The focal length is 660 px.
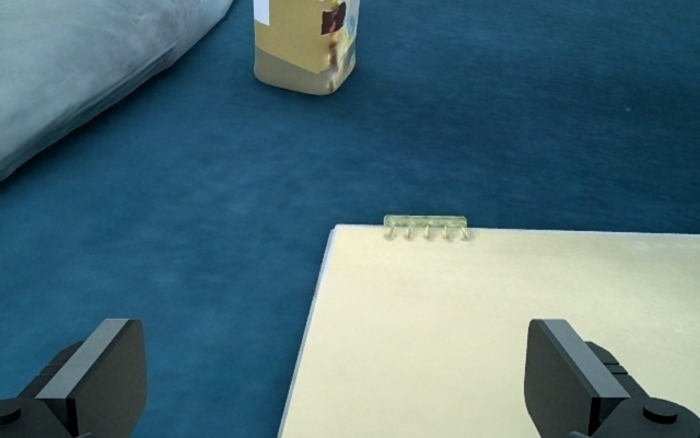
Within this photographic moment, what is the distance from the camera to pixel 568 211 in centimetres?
34.2

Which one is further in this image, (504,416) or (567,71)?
(567,71)

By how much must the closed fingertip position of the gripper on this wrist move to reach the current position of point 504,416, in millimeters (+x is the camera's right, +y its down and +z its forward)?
(58, 41, 82)

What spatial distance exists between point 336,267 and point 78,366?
0.177 metres

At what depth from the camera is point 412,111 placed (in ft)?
1.358

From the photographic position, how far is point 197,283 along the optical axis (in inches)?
11.42

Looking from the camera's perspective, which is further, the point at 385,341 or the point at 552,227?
the point at 552,227

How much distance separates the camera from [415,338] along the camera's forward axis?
26.1 cm

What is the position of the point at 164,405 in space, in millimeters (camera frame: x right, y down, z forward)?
(-68, 68, 241)

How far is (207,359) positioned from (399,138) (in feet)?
0.612

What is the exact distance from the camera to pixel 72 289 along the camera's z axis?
28.4 cm

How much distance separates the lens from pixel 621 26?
53.3 cm

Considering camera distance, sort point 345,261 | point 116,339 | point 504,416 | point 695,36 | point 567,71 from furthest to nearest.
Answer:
1. point 695,36
2. point 567,71
3. point 345,261
4. point 504,416
5. point 116,339

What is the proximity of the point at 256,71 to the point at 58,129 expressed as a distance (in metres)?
0.132

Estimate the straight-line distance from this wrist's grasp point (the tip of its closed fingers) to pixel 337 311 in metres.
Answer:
0.117

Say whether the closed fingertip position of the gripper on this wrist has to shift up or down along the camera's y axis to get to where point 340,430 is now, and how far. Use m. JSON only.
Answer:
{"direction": "down", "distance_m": 0.043}

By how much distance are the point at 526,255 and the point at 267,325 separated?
0.400ft

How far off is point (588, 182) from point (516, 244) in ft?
0.274

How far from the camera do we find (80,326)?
26.8cm

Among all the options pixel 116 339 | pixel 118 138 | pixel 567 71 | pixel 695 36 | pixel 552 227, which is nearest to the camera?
pixel 116 339

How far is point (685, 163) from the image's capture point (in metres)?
0.382

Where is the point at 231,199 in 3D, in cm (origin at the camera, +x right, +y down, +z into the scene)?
(-6.1, -1.0, 33.7)

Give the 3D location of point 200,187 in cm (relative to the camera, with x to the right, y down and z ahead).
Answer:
(-7.8, -1.6, 34.3)

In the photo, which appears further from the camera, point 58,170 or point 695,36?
point 695,36

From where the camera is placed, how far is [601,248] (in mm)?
309

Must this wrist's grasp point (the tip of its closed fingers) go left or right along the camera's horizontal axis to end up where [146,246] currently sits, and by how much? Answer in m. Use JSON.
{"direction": "left", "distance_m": 0.092}

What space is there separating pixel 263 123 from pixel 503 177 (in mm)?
145
